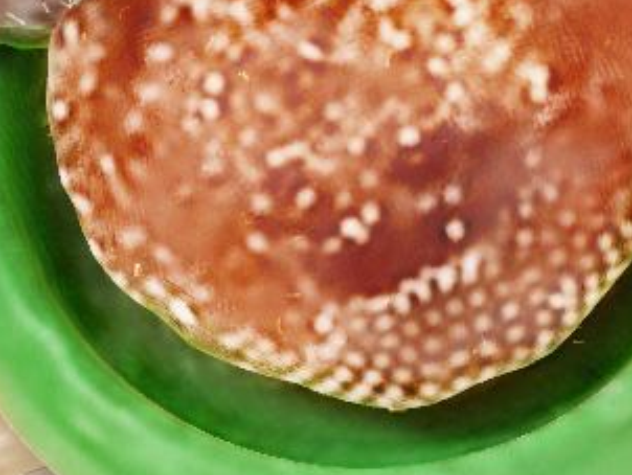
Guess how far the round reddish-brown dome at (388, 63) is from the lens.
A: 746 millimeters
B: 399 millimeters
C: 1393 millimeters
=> B
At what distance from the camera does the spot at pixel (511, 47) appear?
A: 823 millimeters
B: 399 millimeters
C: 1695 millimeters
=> B
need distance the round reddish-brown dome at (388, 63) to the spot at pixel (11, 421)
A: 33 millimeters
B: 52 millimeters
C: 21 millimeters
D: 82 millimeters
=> D
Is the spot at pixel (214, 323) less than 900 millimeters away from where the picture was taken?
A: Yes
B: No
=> A
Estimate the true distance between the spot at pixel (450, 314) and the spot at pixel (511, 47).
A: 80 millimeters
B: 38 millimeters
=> B
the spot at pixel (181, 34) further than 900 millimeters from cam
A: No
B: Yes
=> A
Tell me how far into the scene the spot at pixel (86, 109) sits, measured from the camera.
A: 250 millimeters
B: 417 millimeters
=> B
